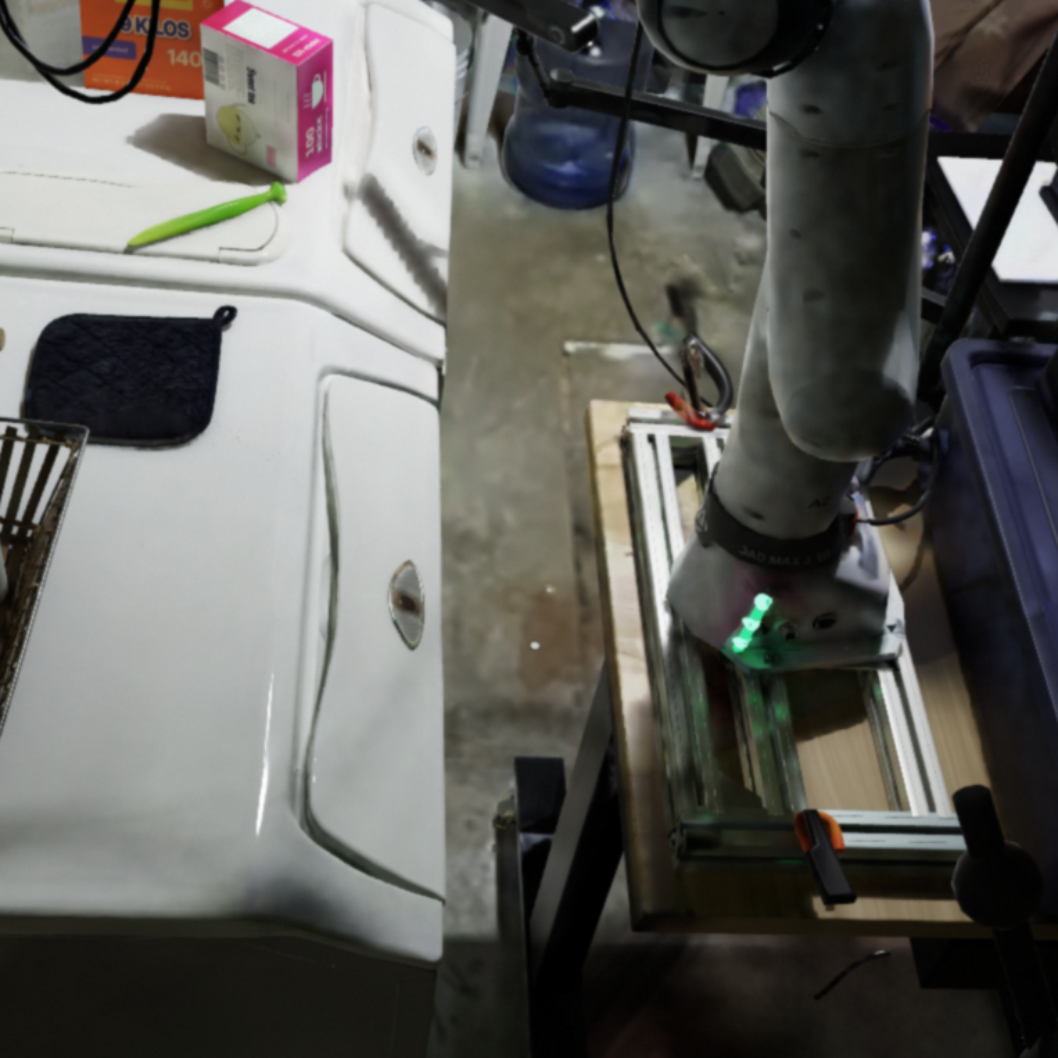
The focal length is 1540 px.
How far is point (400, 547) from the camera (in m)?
1.419
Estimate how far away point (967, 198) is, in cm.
227.4
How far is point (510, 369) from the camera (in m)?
2.879
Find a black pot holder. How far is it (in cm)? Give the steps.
Location: (176, 362)
Endpoints: (27, 385), (219, 374)
Size in pixels = √((219 − 27)² + (385 − 374)²) = 192 px
Actual size ≈ 17.0 cm
Distance from the camera = focal length × actual size ÷ size in pixels = 1540 × 17.0 ÷ 192 = 136.4 cm
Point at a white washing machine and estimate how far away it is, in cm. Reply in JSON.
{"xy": [408, 168], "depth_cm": 179.4}
